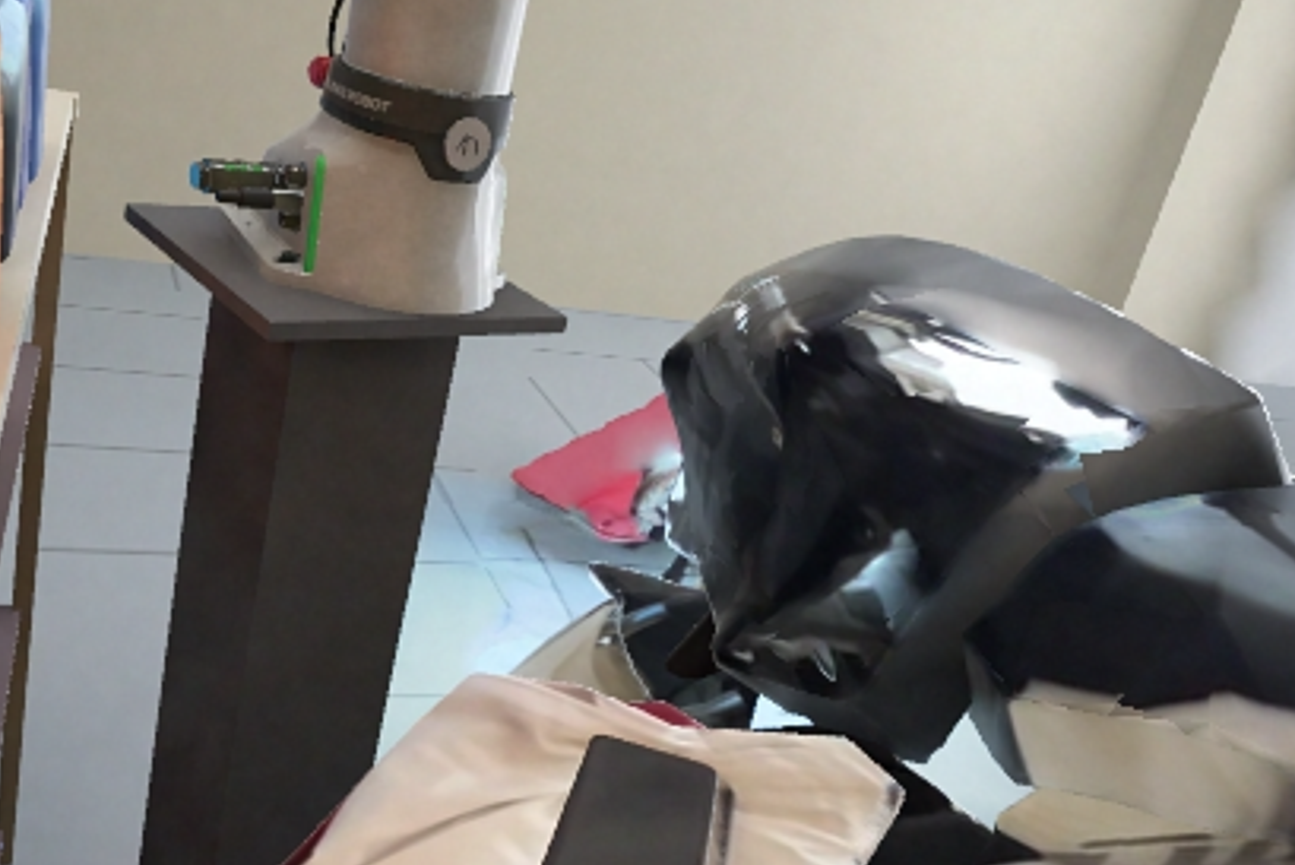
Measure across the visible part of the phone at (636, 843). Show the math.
Real span ≈ 7.7 cm
Edges: (557, 824), (707, 861)
Apparent span = √((707 - 557)² + (861 - 824)²) = 154 px
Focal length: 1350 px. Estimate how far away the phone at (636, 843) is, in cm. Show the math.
Depth = focal length · real span / apparent span = 1350 · 7.7 / 154 = 67.5 cm
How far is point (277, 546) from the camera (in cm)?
93.9
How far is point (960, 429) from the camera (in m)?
1.30
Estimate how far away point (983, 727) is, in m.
1.53
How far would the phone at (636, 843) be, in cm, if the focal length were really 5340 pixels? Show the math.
Depth = focal length · real span / apparent span = 5340 · 7.7 / 154 = 267.0 cm
